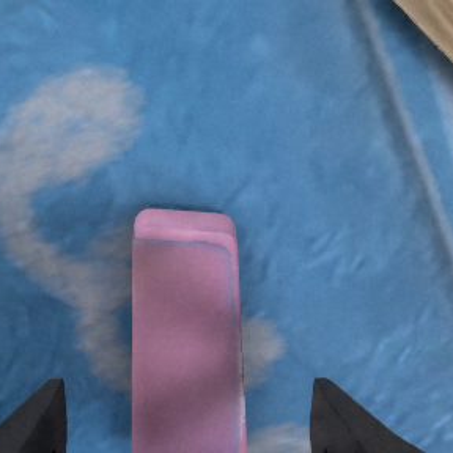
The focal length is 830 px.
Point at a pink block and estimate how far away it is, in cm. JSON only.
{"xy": [186, 258], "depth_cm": 17.1}
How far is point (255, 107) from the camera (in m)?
0.170
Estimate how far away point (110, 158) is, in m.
0.175
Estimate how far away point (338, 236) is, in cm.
18.4
